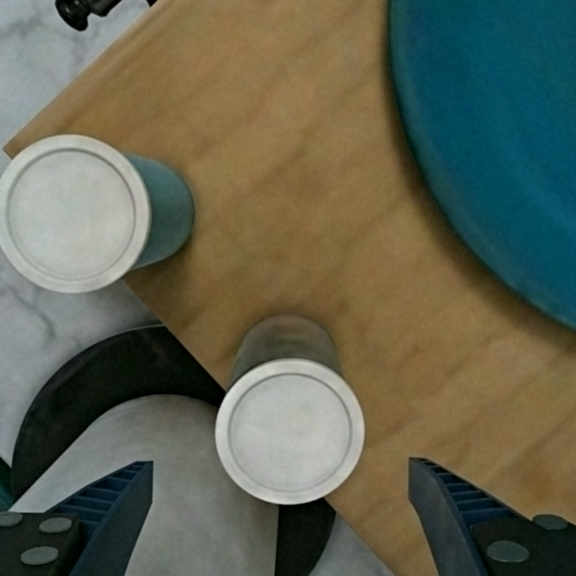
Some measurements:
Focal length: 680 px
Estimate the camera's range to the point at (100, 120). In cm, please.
26.5
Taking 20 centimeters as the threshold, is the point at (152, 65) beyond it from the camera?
Yes.
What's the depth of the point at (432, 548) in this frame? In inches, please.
5.4
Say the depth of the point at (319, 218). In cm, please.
27.0
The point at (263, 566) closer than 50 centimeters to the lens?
Yes.
